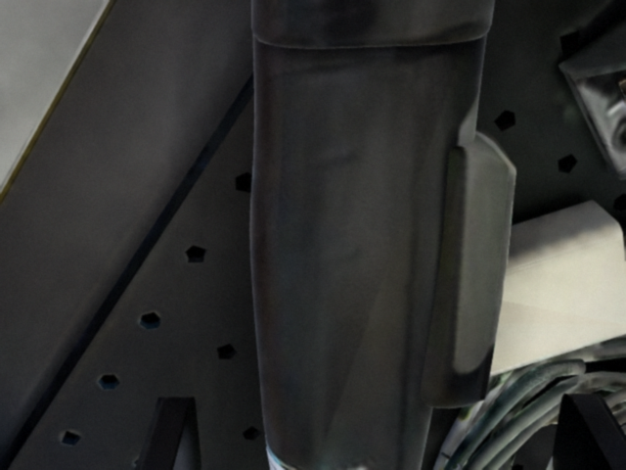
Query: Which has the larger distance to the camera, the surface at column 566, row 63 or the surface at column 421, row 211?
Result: The surface at column 566, row 63.
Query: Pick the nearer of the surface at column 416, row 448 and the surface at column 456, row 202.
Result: The surface at column 456, row 202.
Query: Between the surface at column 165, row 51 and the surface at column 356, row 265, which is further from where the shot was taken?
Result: The surface at column 165, row 51.
